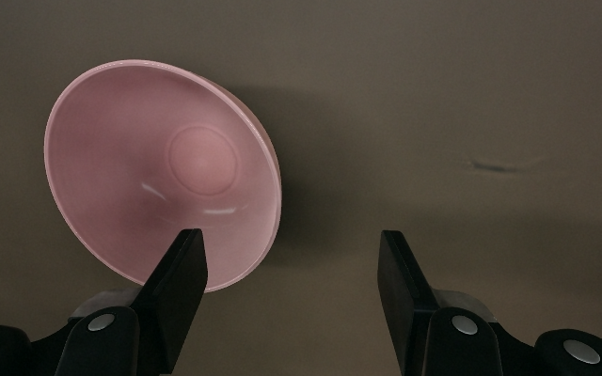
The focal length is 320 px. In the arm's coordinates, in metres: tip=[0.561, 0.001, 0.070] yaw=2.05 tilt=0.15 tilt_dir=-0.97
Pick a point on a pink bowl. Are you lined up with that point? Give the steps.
Pink bowl: pixel (157, 181)
Spot straight below the gripper: (317, 166)
Gap right in the picture: about -0.102 m
Gap up in the picture: about -0.012 m
Picture right, in the arm's axes = (cos(yaw), sin(yaw)) = (cos(2.05), sin(2.05)) = (-0.461, 0.887)
Picture up, in the arm's axes = (-sin(yaw), cos(yaw)) = (-0.887, -0.461)
Move = gap right * picture right + gap up * picture up = -0.102 * (-0.461, 0.887) + (-0.012) * (-0.887, -0.461) = (0.058, -0.085) m
New position = tip + move = (0.561, 0.001) + (0.058, -0.085) = (0.619, -0.084) m
Distance to move = sqrt(0.058^2 + (-0.085)^2) = 0.103 m
Lined up (within 0.02 m)? 0.103 >= 0.02, so no
